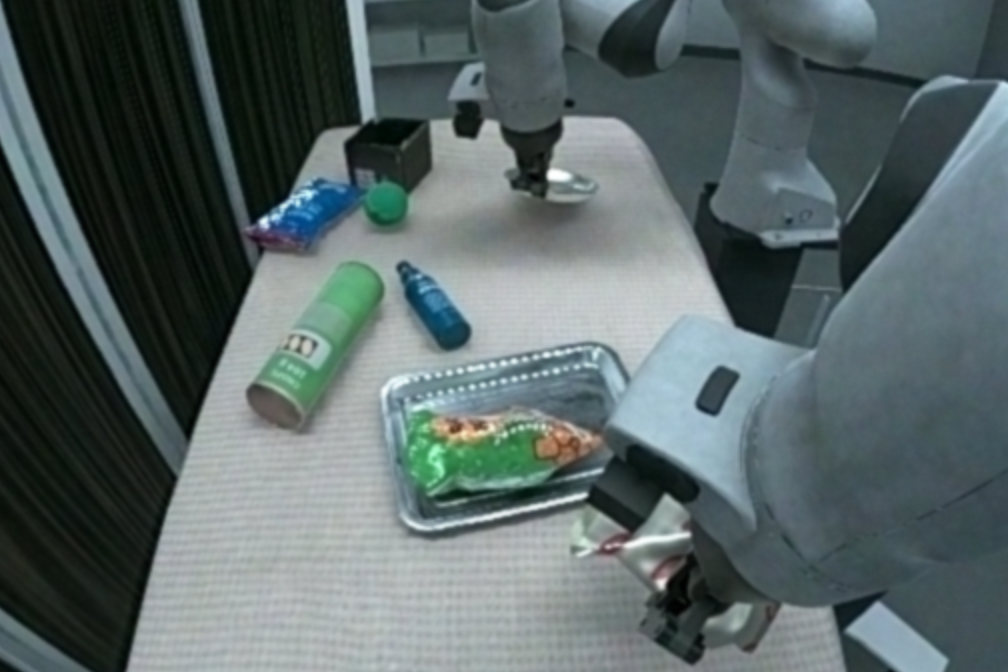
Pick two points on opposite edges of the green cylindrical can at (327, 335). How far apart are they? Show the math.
Physical size ≈ 6.4 cm
Edges: (300, 316), (348, 349)
Size in the image = √((348 - 300)² + (349 - 316)²) = 58 px
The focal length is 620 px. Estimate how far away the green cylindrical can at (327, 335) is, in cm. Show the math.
Depth = focal length × physical size / size in the image = 620 × 6.4 / 58 = 68.4 cm
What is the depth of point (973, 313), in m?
0.088
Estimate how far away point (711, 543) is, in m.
0.237
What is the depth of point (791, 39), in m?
0.634
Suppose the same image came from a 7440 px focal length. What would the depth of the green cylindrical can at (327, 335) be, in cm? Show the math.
Depth = focal length × physical size / size in the image = 7440 × 6.4 / 58 = 821.0 cm
